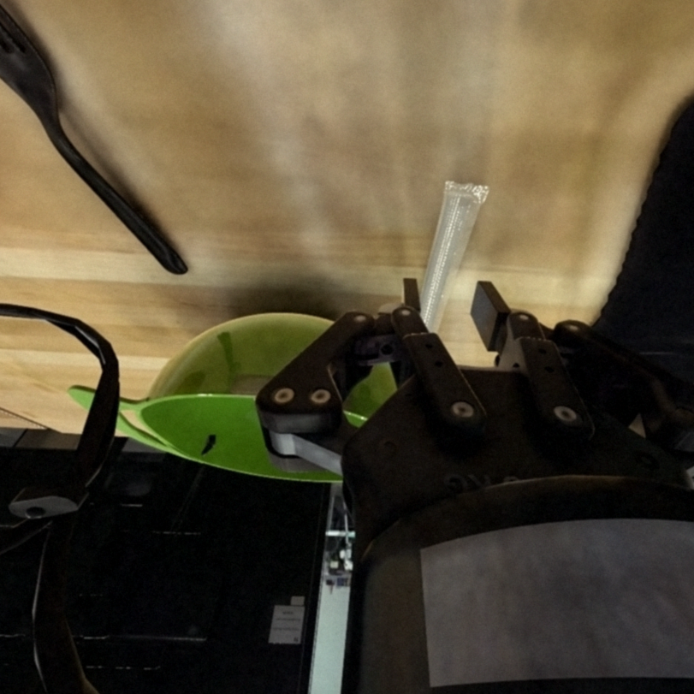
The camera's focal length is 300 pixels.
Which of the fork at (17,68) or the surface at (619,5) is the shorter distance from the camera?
surface at (619,5)

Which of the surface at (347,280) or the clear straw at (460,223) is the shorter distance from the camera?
clear straw at (460,223)

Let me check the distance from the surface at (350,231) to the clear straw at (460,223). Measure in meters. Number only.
0.061

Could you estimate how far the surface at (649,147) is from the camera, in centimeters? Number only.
10.9

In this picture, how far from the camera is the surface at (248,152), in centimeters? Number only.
13.9

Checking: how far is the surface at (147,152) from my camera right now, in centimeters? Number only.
14.7

